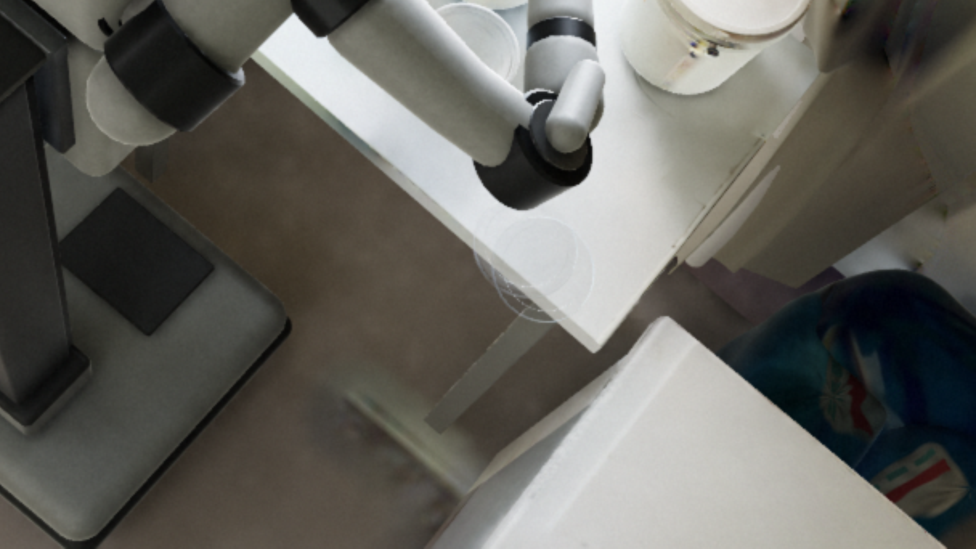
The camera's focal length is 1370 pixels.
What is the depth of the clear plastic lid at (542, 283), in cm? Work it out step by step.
Physical size ≈ 12.4 cm
Opposite edges: (542, 217), (542, 322)
Apparent size = 322 − 217 = 105 px
Distance from the camera = focal length × physical size ÷ apparent size = 1370 × 12.4 ÷ 105 = 161.8 cm
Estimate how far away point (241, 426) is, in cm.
226.7
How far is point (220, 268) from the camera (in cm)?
214.6
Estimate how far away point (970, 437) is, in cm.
196.5
